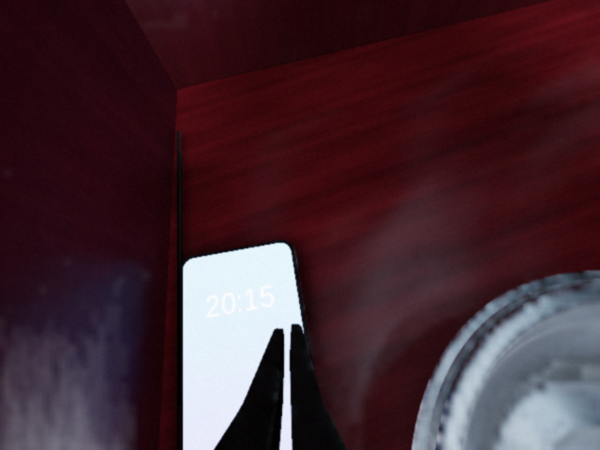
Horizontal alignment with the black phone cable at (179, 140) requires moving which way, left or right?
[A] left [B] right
A
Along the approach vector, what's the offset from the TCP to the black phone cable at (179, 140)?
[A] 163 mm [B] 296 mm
A
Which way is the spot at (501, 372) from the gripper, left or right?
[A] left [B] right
B
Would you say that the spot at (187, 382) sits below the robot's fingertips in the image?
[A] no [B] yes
B
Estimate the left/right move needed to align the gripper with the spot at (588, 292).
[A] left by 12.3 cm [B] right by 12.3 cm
B
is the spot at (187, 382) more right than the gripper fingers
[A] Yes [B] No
B
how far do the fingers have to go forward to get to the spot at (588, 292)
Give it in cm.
1.6 cm
